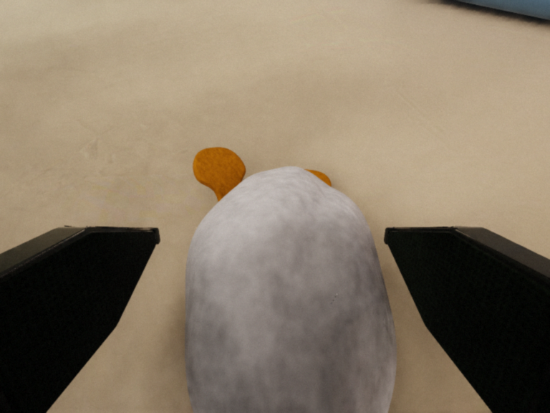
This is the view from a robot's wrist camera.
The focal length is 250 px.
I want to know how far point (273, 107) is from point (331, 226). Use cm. about 14.1 cm
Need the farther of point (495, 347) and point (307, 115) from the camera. point (307, 115)
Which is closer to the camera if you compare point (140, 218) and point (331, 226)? point (331, 226)
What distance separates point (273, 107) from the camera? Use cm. about 18.3 cm
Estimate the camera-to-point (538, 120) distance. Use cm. about 16.9 cm
